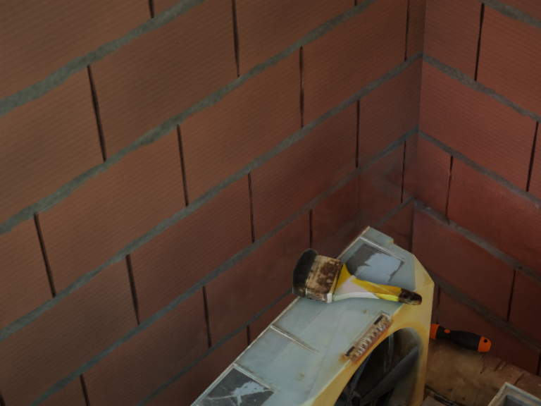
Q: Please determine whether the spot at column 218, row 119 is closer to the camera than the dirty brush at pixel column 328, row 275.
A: No.
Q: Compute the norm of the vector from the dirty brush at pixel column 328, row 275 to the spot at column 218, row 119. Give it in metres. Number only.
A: 0.47
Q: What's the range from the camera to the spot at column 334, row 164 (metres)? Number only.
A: 2.38
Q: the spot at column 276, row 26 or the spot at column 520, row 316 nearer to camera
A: spot at column 276, row 26
